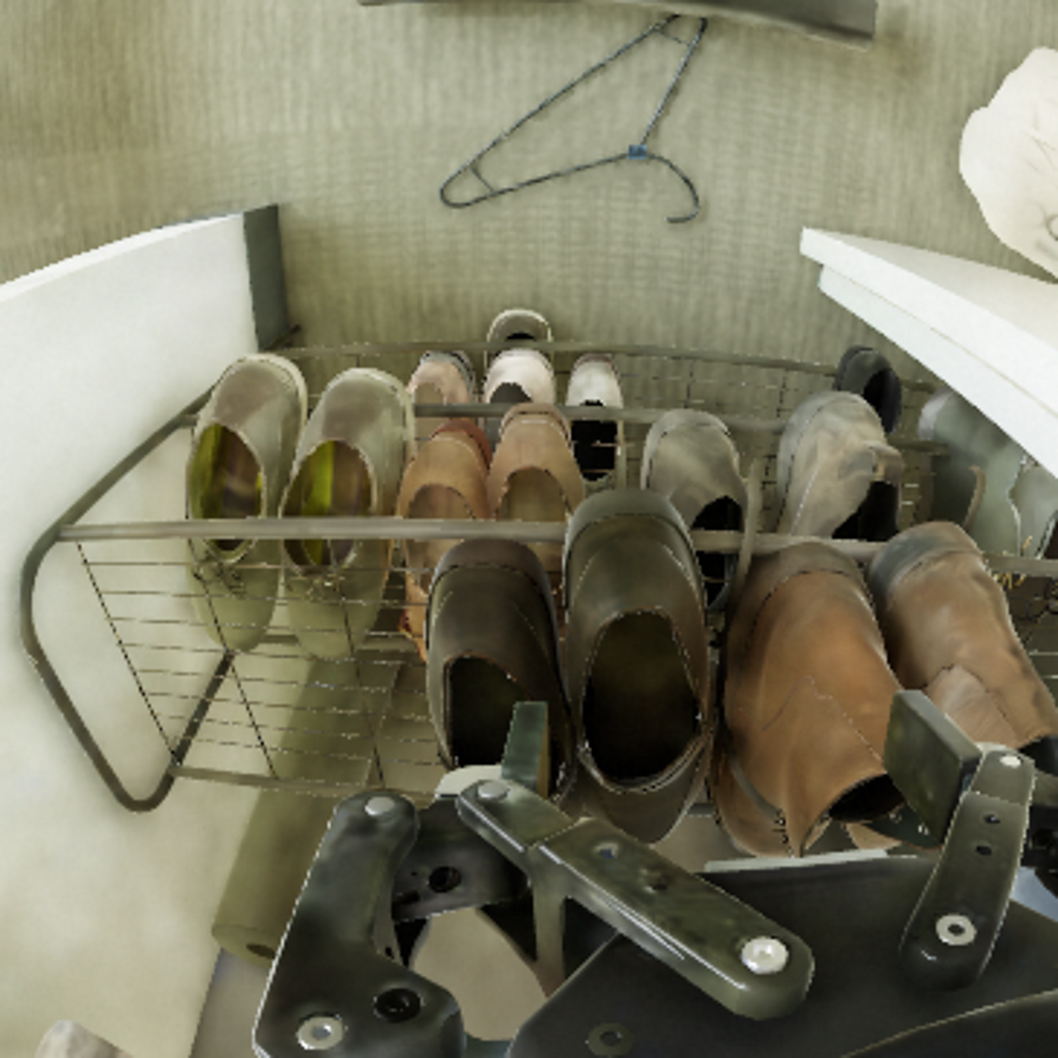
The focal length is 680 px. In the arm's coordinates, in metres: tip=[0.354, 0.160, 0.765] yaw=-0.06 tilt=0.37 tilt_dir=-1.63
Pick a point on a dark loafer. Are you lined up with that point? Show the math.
Dark loafer: at (613, 647)
Going straight down, the gripper lands at: (613, 256)
Error right in the image ≈ -0.020 m
Error up in the image ≈ -0.152 m
Image right, in the arm's axes = (cos(yaw), sin(yaw)) = (cos(-0.06), sin(-0.06)) = (0.998, -0.060)
Image up, in the arm's axes = (-sin(yaw), cos(yaw)) = (0.060, 0.998)
Move = error right · image right + error up · image up = -0.020 · (0.998, -0.060) + (-0.152) · (0.060, 0.998) = (-0.029, -0.150) m
Target = tip + move = (0.354, 0.160) + (-0.029, -0.150) = (0.325, 0.010) m
Distance to move = √((-0.029)² + (-0.150)²) = 0.153 m
Lined up (within 0.02 m)? 0.153 ≥ 0.02, so no
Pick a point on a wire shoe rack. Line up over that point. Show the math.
Wire shoe rack: at (230, 529)
Going straight down, the gripper lands at: (613, 256)
Error right in the image ≈ -0.269 m
Error up in the image ≈ -0.073 m
Image right, in the arm's axes = (cos(yaw), sin(yaw)) = (cos(-0.06), sin(-0.06)) = (0.998, -0.060)
Image up, in the arm's axes = (-sin(yaw), cos(yaw)) = (0.060, 0.998)
Move = error right · image right + error up · image up = -0.269 · (0.998, -0.060) + (-0.073) · (0.060, 0.998) = (-0.273, -0.057) m
Target = tip + move = (0.354, 0.160) + (-0.273, -0.057) = (0.081, 0.103) m
Distance to move = √((-0.273)² + (-0.057)²) = 0.279 m
Lined up before moving (within 0.02 m)? 0.279 ≥ 0.02, so no
